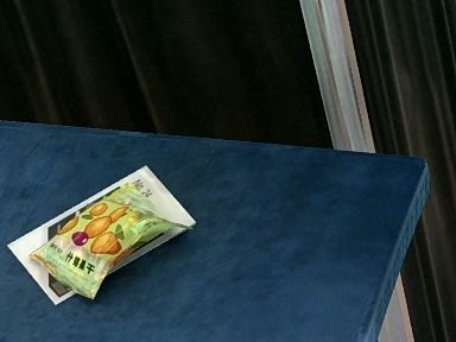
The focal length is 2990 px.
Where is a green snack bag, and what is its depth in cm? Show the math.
Position in the image: (70, 259)
Edge pixels: (54, 278), (156, 207)
Size in pixels = sqrt((156 - 54)**2 + (278 - 207)**2) = 124 px
Actual size ~ 10.6 cm
Distance from the camera = focal length * actual size / size in pixels = 2990 * 10.6 / 124 = 255.6 cm
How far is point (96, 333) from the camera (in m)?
2.445
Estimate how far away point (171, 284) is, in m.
2.463
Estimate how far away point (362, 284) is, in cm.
241.2
